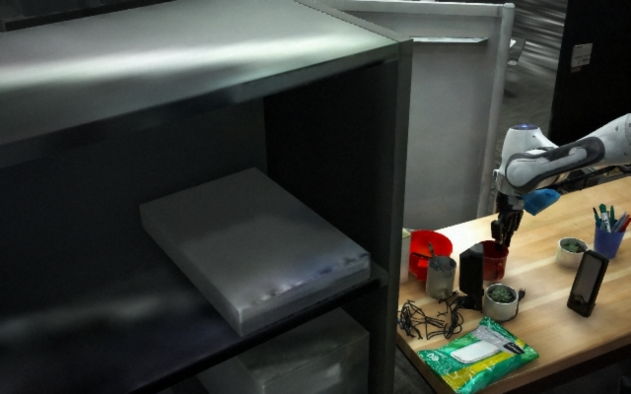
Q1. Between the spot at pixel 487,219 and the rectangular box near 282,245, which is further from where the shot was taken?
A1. the spot at pixel 487,219

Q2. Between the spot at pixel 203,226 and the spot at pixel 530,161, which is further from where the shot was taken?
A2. the spot at pixel 530,161

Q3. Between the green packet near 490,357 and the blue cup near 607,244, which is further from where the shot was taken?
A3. the blue cup

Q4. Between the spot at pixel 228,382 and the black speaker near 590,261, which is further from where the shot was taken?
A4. the black speaker near 590,261

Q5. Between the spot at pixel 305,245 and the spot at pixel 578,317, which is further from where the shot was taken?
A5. the spot at pixel 578,317

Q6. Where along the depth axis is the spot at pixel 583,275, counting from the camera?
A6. 175 cm

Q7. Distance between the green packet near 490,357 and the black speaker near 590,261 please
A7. 37 cm

